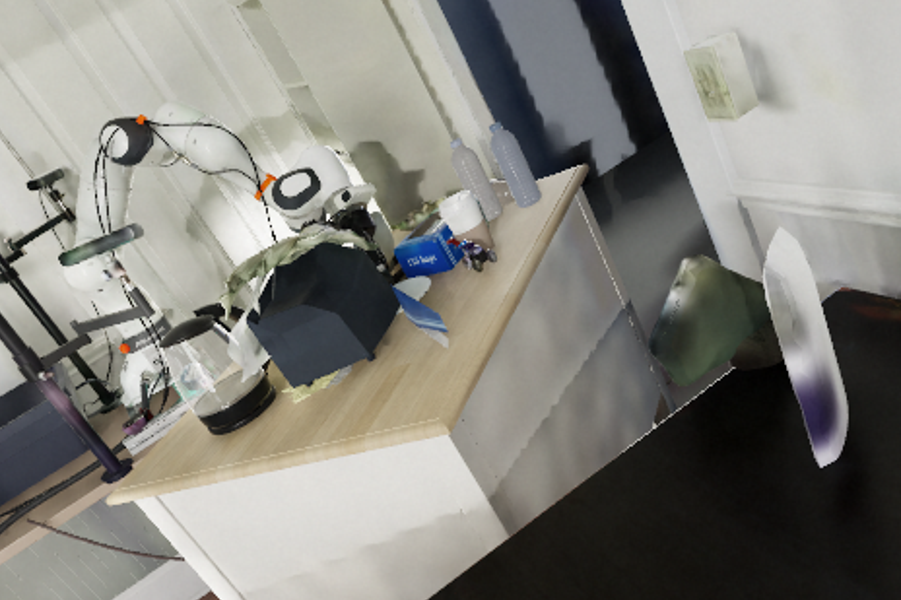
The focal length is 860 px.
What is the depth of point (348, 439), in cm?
142.1
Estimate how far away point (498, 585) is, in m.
1.147
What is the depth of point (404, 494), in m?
1.496
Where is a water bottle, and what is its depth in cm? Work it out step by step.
Pixel: (500, 138)
Edges: (493, 124), (531, 204)
Span in the image = sqrt((531 - 493)^2 + (204 - 124)^2) = 89 px
Actual span: about 19.9 cm
Distance = focal length * actual span / span in the image = 860 * 19.9 / 89 = 192.3 cm
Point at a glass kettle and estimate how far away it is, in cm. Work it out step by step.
Pixel: (200, 366)
Edges: (180, 324), (252, 410)
Span in the image = sqrt((252 - 180)^2 + (410 - 324)^2) = 112 px
Actual span: about 20.7 cm
Distance = focal length * actual span / span in the image = 860 * 20.7 / 112 = 158.9 cm
